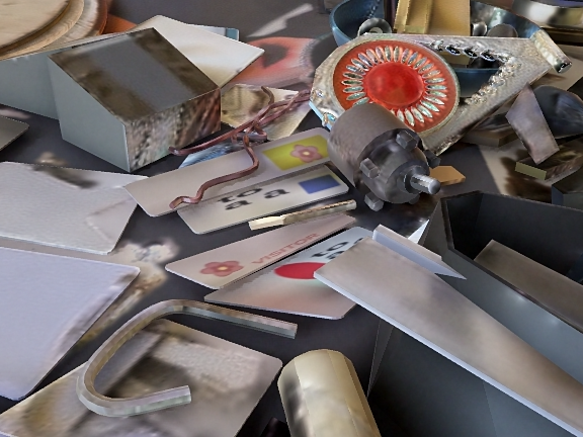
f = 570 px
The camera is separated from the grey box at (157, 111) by 21.5 centimetres.
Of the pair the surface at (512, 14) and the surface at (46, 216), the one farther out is the surface at (512, 14).
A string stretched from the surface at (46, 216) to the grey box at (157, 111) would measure 5.7 centimetres.
